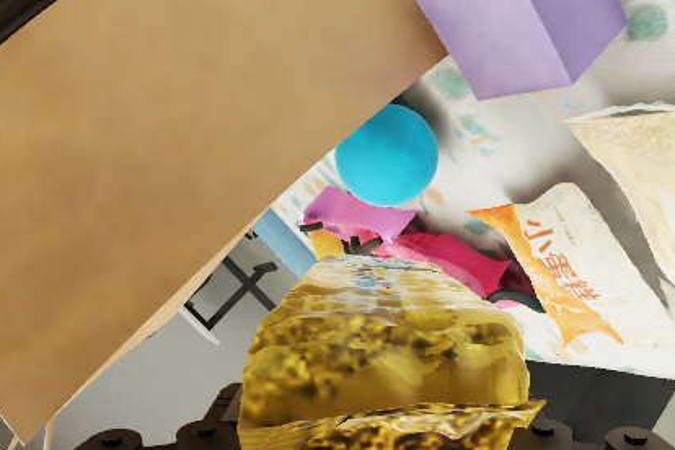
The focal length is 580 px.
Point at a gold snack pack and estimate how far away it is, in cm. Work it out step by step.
Pixel: (395, 375)
Edge pixels: (243, 377), (528, 390)
Apparent span = √((528 - 243)² + (390 - 377)²) = 285 px
Real span ≈ 5.9 cm
Depth = focal length · real span / apparent span = 580 · 5.9 / 285 = 12.0 cm
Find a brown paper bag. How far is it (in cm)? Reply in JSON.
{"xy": [294, 46], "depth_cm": 19.8}
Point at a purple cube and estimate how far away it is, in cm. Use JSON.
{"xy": [494, 10], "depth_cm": 17.7}
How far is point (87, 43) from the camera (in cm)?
17.0
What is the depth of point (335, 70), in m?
0.203
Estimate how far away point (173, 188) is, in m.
0.184
